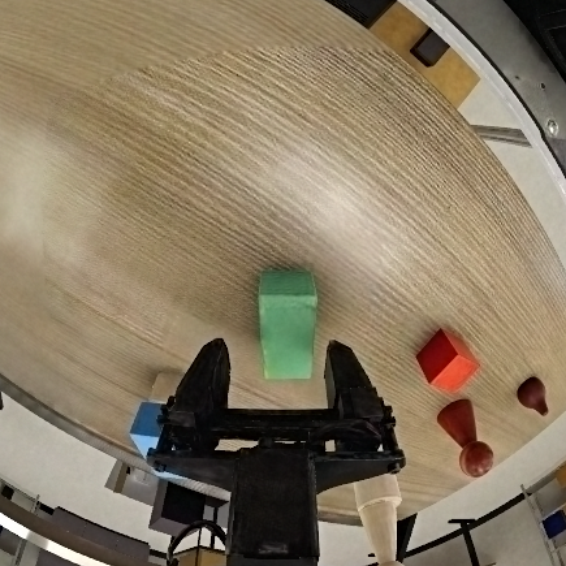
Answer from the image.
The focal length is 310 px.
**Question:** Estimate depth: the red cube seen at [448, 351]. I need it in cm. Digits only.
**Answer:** 18.1

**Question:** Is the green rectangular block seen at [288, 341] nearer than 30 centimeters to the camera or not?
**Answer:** Yes.

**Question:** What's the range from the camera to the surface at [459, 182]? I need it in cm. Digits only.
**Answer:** 15.2

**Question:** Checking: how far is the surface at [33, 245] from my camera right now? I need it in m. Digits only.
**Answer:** 0.164

